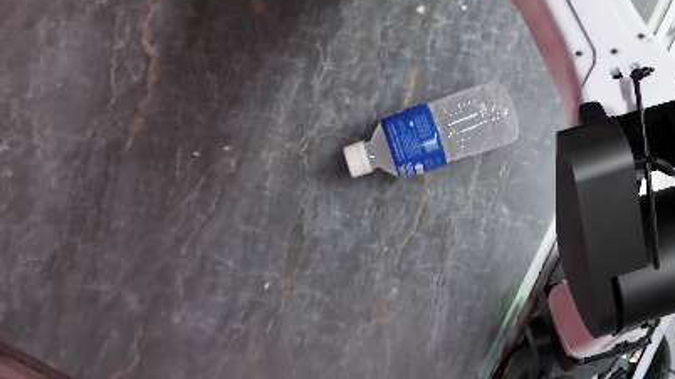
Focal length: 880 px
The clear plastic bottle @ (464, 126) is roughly 2.2in across.
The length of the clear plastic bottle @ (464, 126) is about 5.5in.
